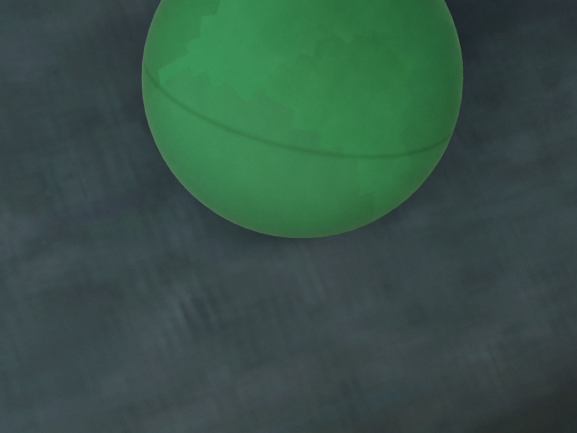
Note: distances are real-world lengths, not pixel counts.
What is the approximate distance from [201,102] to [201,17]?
16mm

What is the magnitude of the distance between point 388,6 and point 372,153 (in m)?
0.027

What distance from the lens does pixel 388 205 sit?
19.0 centimetres

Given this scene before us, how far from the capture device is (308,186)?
0.581ft

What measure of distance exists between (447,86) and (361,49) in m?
0.022

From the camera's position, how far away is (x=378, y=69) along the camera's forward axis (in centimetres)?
17.1

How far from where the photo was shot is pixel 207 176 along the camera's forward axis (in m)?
0.183

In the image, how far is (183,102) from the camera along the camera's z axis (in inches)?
6.98

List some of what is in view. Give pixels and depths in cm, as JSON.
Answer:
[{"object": "green ball", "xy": [308, 81], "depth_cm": 16.8}]

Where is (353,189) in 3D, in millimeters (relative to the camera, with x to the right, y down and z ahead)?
(12, -5, 179)

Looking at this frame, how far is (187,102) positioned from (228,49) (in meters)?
0.013

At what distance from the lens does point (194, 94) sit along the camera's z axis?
175mm

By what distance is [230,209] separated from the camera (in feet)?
0.618

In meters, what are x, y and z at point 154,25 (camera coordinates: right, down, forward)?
(-0.026, -0.037, 0.188)

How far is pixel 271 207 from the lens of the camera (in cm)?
18.2
